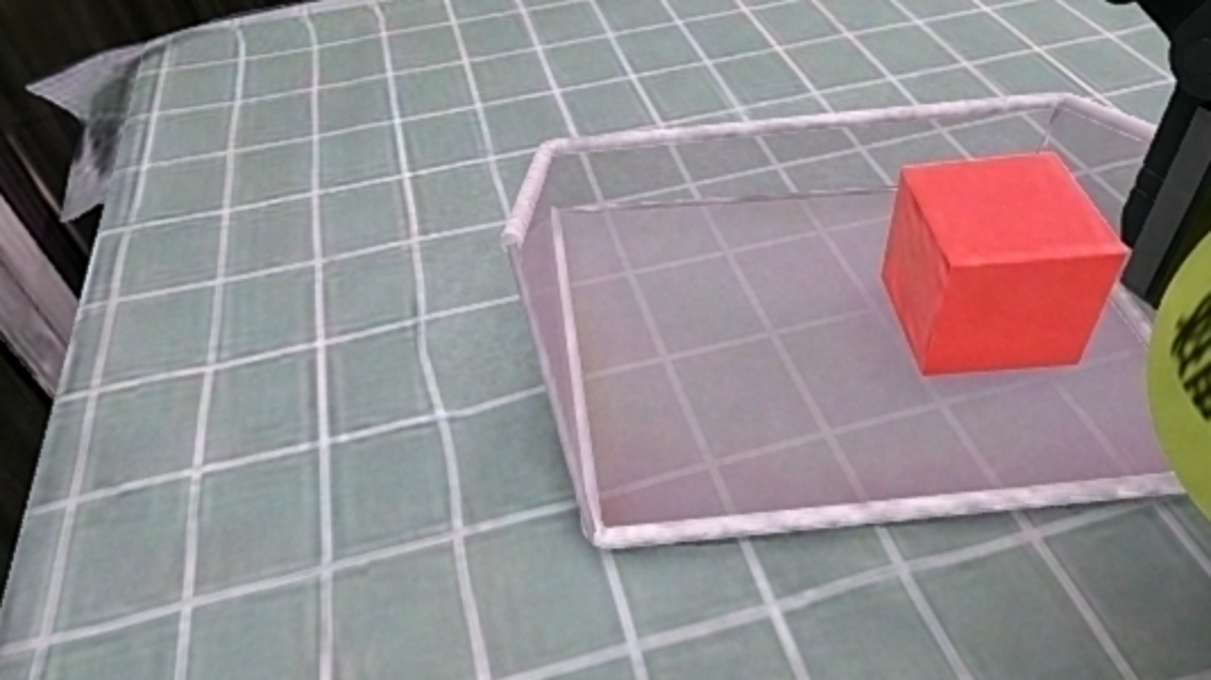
**Question:** need width of the red cube
A) 7.8 cm
B) 13.6 cm
**Answer:** A

